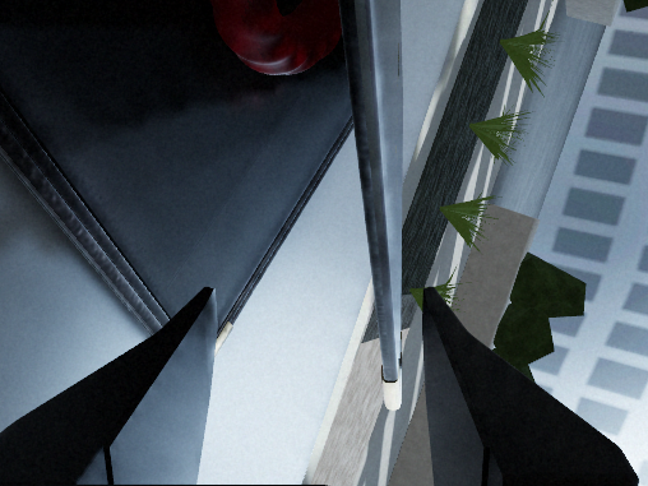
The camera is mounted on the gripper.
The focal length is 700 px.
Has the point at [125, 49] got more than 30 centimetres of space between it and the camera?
No.
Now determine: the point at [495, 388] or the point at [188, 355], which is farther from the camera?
The point at [188, 355].
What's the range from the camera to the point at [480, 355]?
Approximately 13.9 centimetres.
